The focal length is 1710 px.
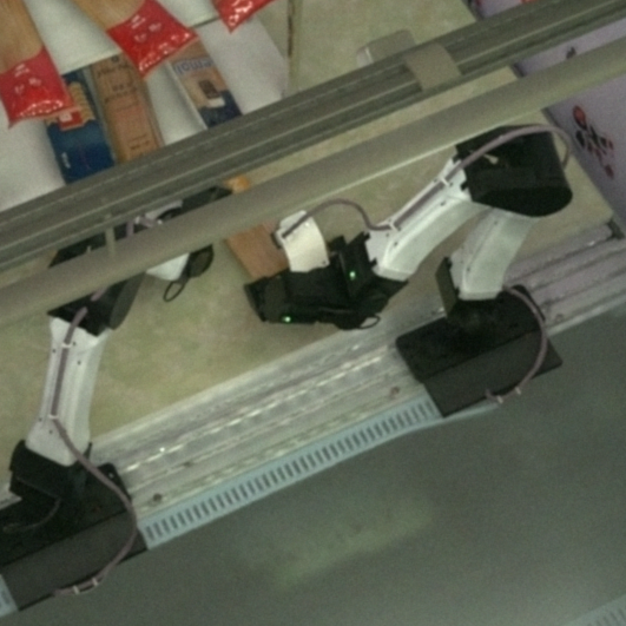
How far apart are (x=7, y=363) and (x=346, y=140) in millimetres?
589

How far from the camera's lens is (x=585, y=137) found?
2492 millimetres

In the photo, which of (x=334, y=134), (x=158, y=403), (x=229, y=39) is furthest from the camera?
(x=229, y=39)

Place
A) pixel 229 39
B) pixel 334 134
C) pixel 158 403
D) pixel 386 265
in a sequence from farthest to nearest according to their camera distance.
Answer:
pixel 229 39 → pixel 158 403 → pixel 386 265 → pixel 334 134

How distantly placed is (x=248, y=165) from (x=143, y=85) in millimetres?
1176

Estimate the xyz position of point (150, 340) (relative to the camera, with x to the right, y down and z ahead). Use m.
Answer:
(-0.219, 0.036, 2.294)

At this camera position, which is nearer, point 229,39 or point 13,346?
point 13,346

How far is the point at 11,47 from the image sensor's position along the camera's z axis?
206.4 centimetres

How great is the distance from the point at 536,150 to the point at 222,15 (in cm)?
43.9

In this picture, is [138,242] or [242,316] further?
[242,316]

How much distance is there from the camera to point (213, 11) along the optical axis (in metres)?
2.143

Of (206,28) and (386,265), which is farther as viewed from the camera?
(206,28)

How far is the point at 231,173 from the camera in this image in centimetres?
124.8

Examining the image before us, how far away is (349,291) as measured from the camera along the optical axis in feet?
6.849

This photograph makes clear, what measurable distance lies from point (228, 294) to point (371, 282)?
1.086 ft

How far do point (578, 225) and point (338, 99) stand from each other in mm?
1199

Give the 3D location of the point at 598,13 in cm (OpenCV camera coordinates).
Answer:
(21.8, -22.9, 131.6)

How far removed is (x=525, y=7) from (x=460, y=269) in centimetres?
85.0

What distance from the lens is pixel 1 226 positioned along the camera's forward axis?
1.201 m

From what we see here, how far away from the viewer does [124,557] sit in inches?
83.41

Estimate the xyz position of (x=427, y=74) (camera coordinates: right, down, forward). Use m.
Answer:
(0.084, -0.175, 1.262)

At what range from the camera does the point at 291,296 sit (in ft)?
6.821

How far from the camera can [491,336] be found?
2.265 metres
